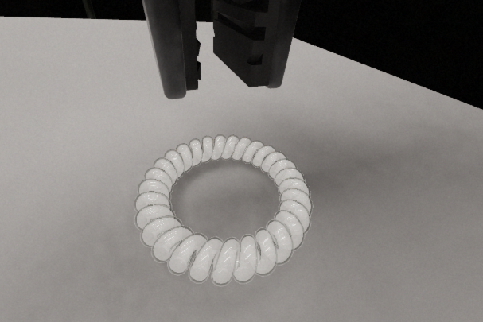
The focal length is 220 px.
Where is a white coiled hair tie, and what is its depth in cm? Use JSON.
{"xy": [177, 251], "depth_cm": 4.6}
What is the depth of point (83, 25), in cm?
27.8
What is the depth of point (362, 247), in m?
0.06
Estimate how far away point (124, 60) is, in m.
0.18
